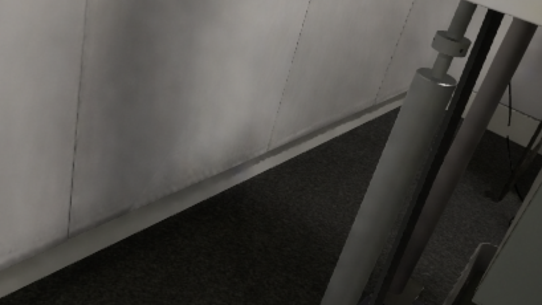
The nearer to the camera, of the cabinet door @ [354, 11] and the surface at [68, 183], is the surface at [68, 183].
In camera coordinates, the surface at [166, 90] has a depth of 101.5cm.
Measured from the camera, the surface at [130, 174] is 104.1cm away.
From where the picture was taken, the surface at [334, 35] is about 144.7cm away.
The surface at [497, 215] lies at roughly 174.2cm from the camera.
